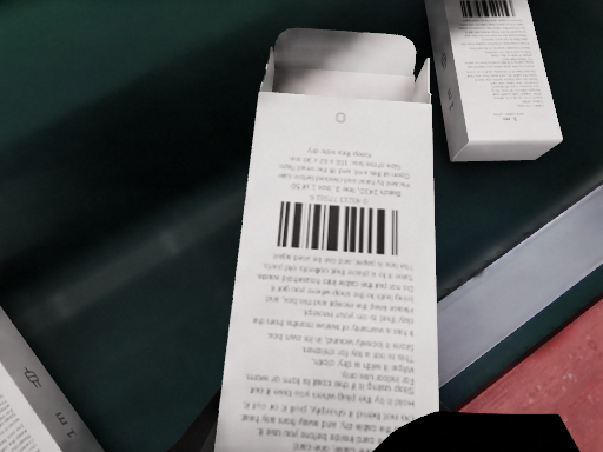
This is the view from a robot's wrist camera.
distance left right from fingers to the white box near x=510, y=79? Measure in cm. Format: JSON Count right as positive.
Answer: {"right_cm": 13.5}
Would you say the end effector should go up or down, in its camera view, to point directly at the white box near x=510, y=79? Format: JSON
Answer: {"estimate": "up"}
